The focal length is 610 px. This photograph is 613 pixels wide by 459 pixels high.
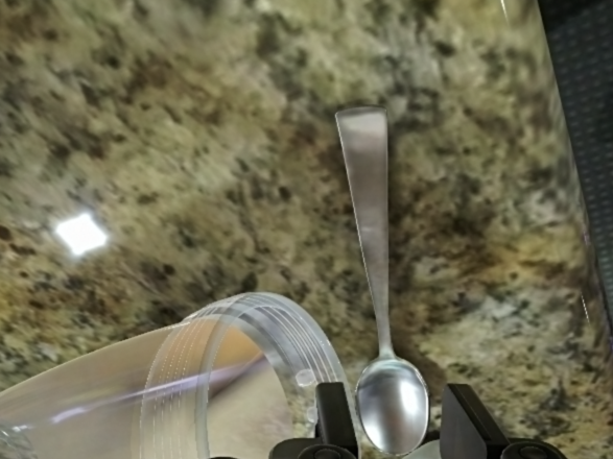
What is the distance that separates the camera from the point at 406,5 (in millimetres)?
165

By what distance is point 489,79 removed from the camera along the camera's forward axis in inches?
6.95

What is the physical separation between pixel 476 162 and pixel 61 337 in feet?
0.641

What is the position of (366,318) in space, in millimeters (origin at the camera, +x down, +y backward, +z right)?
(36, -248, 24)

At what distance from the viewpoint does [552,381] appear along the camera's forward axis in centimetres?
26.3

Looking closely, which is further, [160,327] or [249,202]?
[160,327]

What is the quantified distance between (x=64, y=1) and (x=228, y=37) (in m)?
0.047

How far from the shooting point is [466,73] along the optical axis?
0.577 feet

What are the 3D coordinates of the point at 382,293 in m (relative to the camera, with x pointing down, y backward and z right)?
(0.024, -0.224, 0.028)

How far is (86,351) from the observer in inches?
11.00

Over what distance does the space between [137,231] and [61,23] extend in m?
0.079

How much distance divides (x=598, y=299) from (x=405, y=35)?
5.34 inches

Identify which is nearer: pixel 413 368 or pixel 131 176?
pixel 131 176

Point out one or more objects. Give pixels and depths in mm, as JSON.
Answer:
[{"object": "metal spoon", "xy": [400, 404], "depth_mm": 276}]

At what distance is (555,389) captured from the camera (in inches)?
10.51

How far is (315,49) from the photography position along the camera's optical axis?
0.176m

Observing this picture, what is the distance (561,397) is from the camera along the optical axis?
270 millimetres

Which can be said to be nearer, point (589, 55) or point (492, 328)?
point (492, 328)
